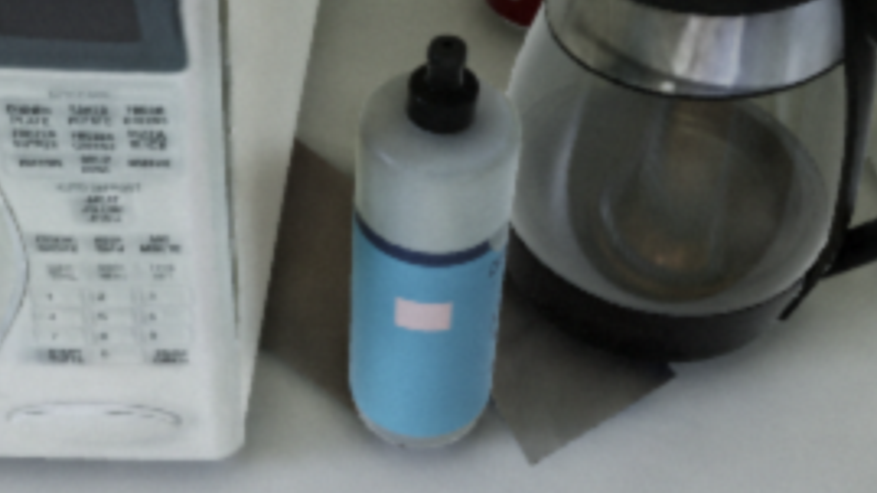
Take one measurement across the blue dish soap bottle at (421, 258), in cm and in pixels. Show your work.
Actual span: about 6.1 cm
Edge pixels: (352, 252), (505, 267)
Span in the image = sqrt((505 - 352)^2 + (267 - 252)^2) = 154 px
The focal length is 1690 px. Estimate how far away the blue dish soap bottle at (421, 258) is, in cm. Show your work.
Depth = focal length * actual span / span in the image = 1690 * 6.1 / 154 = 66.9 cm
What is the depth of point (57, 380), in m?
0.667
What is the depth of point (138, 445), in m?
0.707
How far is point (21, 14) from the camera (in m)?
0.526
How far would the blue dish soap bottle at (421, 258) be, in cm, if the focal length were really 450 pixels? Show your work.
Depth = focal length * actual span / span in the image = 450 * 6.1 / 154 = 17.8 cm
